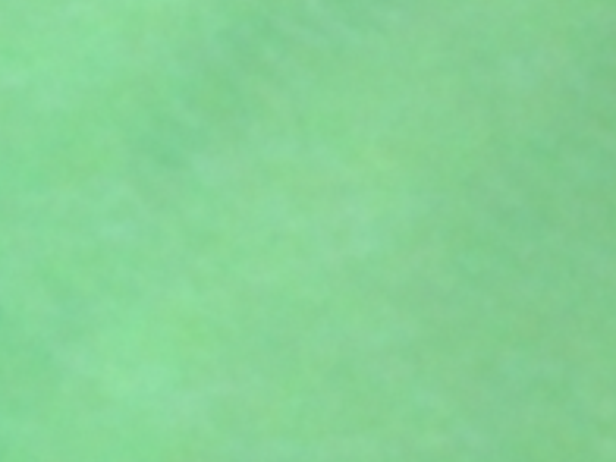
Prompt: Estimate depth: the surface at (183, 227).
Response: 8.1 inches

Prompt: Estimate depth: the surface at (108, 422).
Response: 7.8 inches

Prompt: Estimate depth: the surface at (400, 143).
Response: 8.2 inches

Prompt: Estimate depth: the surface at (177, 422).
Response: 7.8 inches

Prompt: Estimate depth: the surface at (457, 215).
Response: 8.1 inches

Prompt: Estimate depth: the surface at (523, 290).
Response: 7.9 inches

